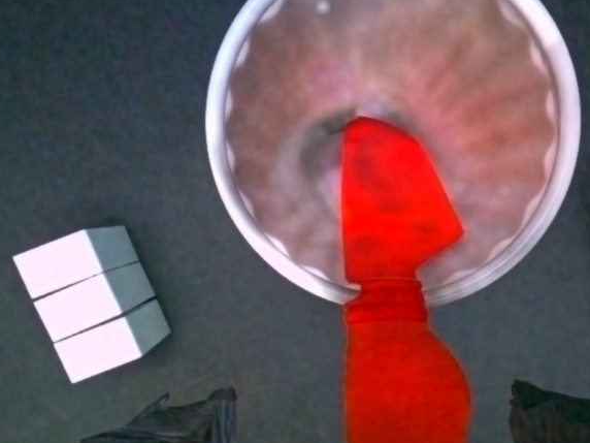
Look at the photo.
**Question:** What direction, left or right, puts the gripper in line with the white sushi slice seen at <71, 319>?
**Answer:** left

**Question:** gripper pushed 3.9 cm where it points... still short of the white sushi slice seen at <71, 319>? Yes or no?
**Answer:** yes

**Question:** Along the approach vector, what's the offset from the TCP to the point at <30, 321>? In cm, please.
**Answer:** approx. 13.2 cm

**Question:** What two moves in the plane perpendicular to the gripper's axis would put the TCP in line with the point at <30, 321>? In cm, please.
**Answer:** 18.1 cm to the left, 4.1 cm down

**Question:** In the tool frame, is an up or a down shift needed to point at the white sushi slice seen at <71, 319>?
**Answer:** down

